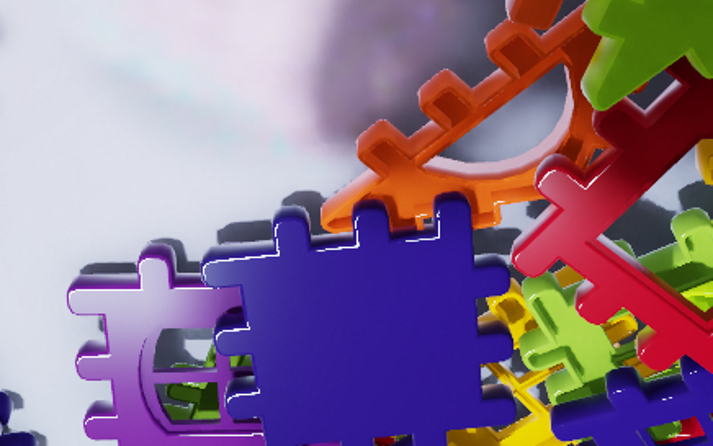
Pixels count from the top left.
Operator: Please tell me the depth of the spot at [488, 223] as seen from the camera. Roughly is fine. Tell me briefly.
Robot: About 18 centimetres.
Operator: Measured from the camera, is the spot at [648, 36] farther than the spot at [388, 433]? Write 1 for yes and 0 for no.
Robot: 0
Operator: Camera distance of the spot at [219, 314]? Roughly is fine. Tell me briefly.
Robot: Approximately 19 centimetres.
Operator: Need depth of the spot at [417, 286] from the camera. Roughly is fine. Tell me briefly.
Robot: Maybe 18 centimetres.
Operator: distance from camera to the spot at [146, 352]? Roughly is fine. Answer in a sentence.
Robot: It's roughly 19 centimetres from the lens.
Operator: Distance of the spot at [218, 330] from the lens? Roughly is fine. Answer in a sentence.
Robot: The depth is 18 centimetres.
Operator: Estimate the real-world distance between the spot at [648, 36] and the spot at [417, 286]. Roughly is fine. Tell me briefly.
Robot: Around 6 centimetres, point to point.
